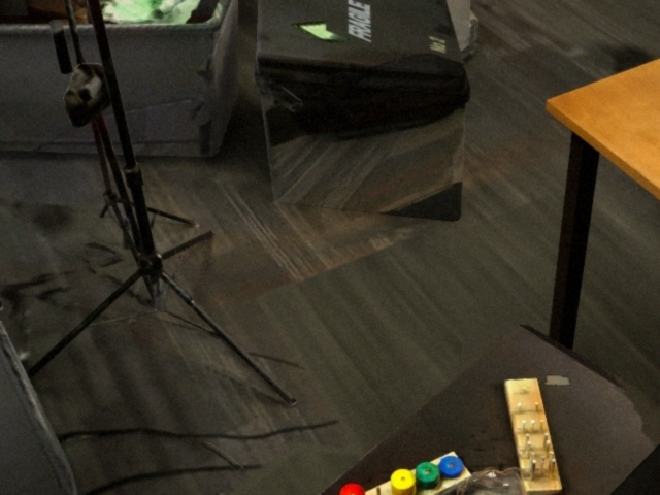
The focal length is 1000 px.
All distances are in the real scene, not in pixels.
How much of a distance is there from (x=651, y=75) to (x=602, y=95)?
11.5 cm

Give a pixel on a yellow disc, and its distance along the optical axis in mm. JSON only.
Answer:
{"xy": [399, 484], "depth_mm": 1458}

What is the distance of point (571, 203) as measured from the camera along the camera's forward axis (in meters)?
1.93

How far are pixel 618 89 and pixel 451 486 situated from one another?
81.2 cm

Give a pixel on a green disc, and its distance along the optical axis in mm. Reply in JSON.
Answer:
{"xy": [431, 475], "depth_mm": 1477}

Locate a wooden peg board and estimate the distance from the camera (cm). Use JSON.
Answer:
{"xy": [535, 435], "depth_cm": 154.4}

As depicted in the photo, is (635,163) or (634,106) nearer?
(635,163)

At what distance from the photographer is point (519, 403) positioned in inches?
61.81

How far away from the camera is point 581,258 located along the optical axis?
6.618 ft

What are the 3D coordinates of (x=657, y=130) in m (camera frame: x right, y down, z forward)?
(0.567, -0.203, 1.729)

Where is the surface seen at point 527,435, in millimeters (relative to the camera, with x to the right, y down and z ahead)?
(297, 283, 1502)

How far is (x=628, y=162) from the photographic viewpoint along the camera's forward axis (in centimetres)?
166.8

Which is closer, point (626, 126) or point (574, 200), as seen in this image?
point (626, 126)

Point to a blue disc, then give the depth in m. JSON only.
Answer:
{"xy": [452, 470], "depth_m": 1.494}

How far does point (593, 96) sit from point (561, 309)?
1.631 ft

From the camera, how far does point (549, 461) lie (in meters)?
1.48

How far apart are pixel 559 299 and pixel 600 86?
48.1cm

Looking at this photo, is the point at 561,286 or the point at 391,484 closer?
the point at 391,484

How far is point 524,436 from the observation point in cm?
154.4

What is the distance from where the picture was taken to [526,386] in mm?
1619

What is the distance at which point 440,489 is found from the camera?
1483 mm
